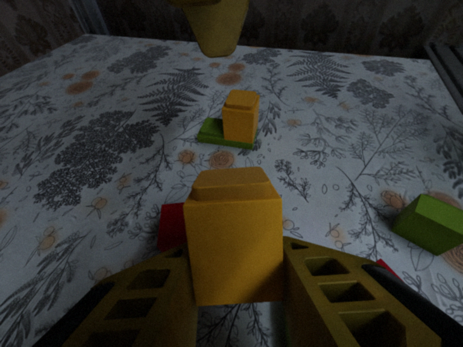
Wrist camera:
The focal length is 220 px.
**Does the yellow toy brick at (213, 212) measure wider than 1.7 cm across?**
Yes.

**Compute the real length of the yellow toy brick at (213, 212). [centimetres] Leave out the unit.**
5

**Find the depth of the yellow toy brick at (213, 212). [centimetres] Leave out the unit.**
7

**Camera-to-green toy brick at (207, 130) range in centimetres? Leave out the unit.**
24

